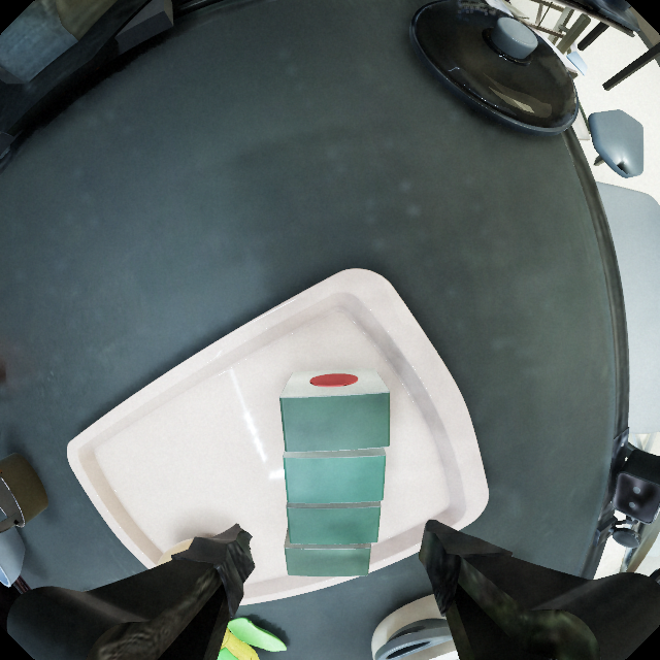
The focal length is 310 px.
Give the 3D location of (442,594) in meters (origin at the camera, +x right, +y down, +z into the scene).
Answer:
(0.032, 0.074, 0.059)

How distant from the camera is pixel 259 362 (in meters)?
0.133

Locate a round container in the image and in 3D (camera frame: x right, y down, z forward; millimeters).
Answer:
[27,484], at (-235, 120, 130)

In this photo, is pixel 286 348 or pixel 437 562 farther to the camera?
pixel 286 348

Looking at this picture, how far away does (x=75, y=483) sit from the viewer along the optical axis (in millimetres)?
144

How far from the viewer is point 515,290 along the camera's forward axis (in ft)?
0.435

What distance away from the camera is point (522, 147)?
0.411 feet

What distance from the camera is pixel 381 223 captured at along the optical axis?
0.427 ft

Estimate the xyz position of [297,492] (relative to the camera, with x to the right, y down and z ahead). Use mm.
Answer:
(-12, 59, 100)

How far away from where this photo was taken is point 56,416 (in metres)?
0.140

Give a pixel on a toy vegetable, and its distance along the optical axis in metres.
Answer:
(255, 634), 0.153 metres

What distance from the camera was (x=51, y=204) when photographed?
0.128 metres

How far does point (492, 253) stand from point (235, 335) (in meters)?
0.125

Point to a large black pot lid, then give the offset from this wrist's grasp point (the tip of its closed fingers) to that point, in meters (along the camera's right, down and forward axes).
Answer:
(541,90), offset (0.119, -0.209, 0.022)

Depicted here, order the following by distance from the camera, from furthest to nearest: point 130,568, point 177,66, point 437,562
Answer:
point 130,568
point 177,66
point 437,562

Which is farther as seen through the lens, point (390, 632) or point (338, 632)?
point (338, 632)

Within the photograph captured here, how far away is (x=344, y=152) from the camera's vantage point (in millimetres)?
127

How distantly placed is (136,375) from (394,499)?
149 mm

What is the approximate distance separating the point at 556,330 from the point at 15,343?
349 mm

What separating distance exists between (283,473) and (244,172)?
147mm
